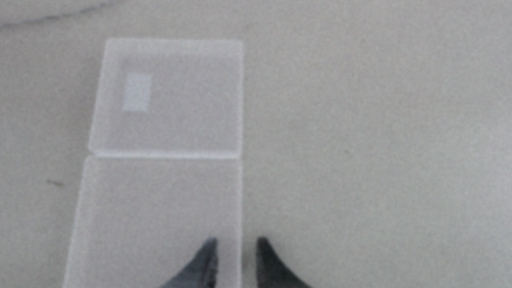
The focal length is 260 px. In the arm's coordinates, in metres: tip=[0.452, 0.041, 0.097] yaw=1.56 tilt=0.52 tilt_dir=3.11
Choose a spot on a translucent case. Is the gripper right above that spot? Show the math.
Translucent case: pixel (170, 108)
Going straight down, the gripper lands at: (236, 250)
Error right in the picture ≈ -0.052 m
Error up in the picture ≈ 0.103 m
Picture right, in the arm's axes = (cos(yaw), sin(yaw)) = (cos(1.56), sin(1.56)) = (0.011, 1.000)
Picture up, in the arm's axes = (-sin(yaw), cos(yaw)) = (-1.000, 0.011)
Move = error right × picture right + error up × picture up = -0.052 × (0.011, 1.000) + 0.103 × (-1.000, 0.011) = (-0.104, -0.051) m
New position = tip + move = (0.452, 0.041) + (-0.104, -0.051) = (0.348, -0.010) m
Distance to move = √((-0.104)² + (-0.051)²) = 0.116 m
Lined up (within 0.02 m)? 0.116 ≥ 0.02, so no
